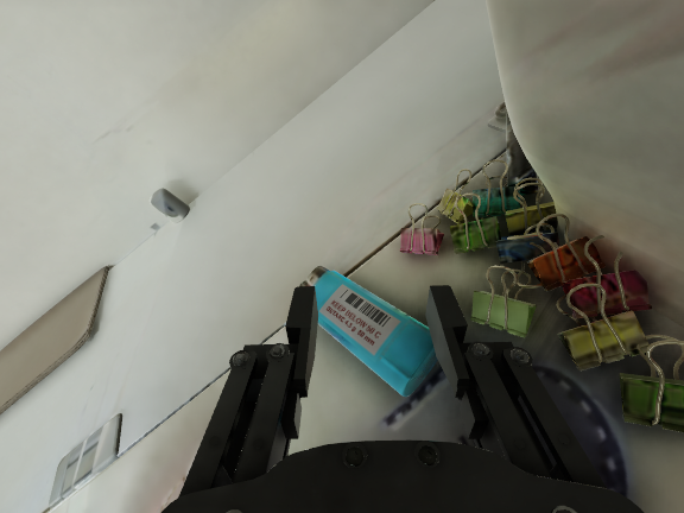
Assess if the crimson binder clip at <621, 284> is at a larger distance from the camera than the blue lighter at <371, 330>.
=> No.
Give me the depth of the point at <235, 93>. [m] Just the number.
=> 0.321
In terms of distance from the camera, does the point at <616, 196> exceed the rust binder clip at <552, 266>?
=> No.
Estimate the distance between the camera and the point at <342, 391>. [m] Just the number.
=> 0.139
